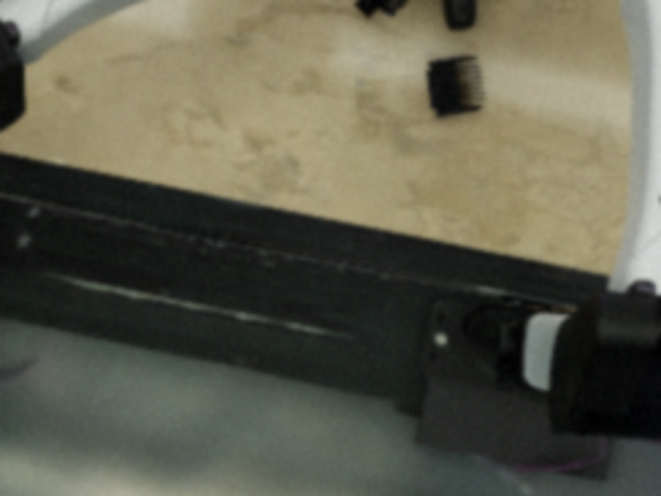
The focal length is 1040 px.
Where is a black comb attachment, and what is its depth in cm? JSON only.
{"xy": [442, 85], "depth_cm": 92.4}
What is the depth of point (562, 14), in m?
0.925
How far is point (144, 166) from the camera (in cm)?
94.9
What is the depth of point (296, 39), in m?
0.931
